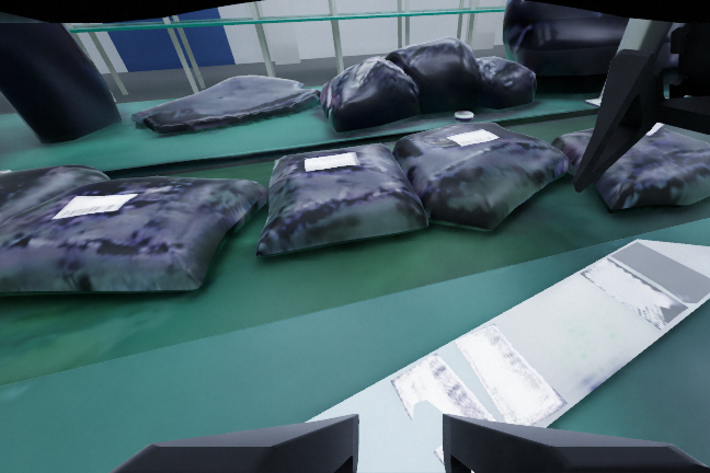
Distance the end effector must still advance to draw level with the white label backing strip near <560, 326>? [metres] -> 0.089 m
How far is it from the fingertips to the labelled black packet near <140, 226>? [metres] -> 0.281 m
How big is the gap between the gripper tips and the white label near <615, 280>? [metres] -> 0.205 m
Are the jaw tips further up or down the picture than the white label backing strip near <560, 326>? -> down
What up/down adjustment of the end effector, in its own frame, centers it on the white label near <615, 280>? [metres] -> up 0.050 m
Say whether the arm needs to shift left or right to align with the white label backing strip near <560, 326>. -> right
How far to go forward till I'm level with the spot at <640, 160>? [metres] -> 0.202 m
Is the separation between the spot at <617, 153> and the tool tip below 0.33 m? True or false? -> true
